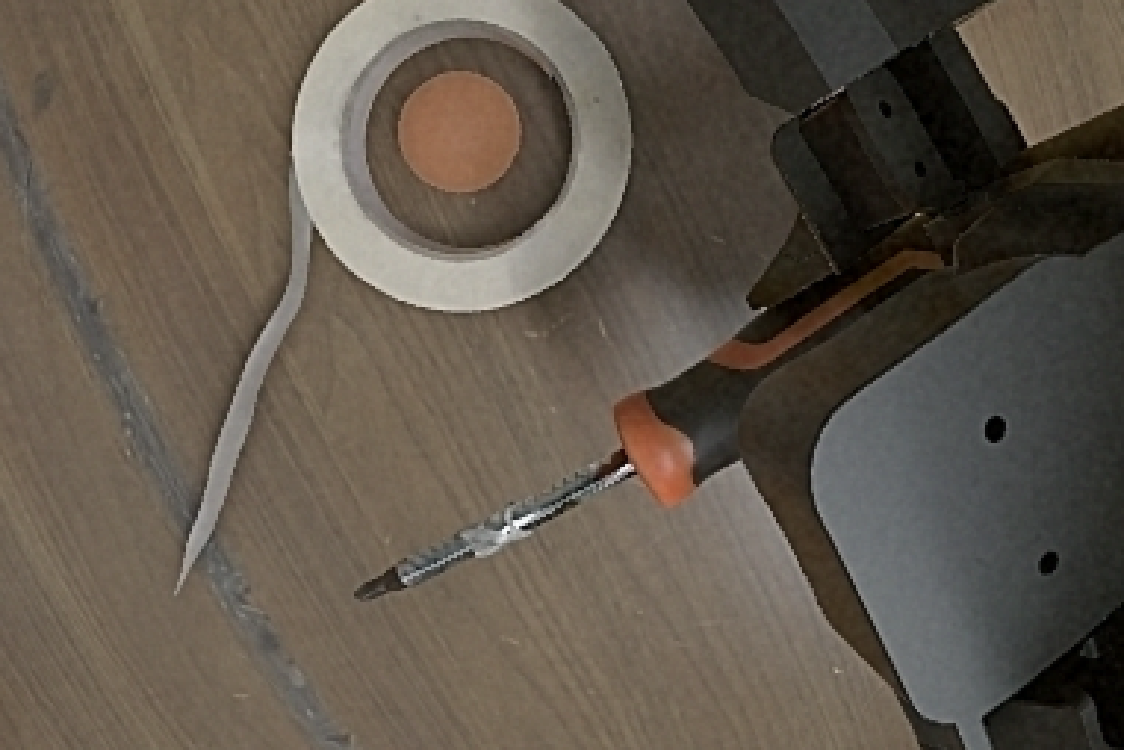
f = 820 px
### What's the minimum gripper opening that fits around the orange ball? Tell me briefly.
Probably around 39 mm.

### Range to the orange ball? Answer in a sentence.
It's 252 mm away.

